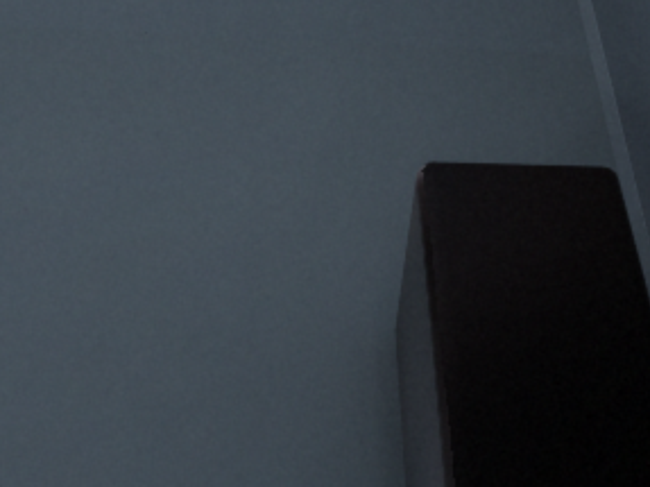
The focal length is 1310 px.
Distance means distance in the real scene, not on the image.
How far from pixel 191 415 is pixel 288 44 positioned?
0.633ft

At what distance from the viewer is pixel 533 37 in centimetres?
55.5

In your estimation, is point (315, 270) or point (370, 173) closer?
point (315, 270)

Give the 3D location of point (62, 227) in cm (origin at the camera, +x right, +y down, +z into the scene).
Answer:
(-9.3, -0.6, 46.2)

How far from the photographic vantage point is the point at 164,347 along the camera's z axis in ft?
1.400

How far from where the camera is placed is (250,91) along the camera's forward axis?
0.520 metres

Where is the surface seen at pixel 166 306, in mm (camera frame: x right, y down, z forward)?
(-53, 21, 439)

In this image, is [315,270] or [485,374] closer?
[485,374]

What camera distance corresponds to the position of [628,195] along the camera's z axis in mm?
487

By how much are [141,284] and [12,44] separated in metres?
0.145

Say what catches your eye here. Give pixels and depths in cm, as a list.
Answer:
- dark brown box [546, 447]: 31.1 cm

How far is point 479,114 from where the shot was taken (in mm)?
518

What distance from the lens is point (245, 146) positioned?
1.631ft

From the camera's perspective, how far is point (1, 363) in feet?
1.374

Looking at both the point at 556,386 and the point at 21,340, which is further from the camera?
the point at 21,340

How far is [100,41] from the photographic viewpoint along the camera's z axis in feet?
1.761

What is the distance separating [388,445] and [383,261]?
3.06 inches

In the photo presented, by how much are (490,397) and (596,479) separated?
0.106ft
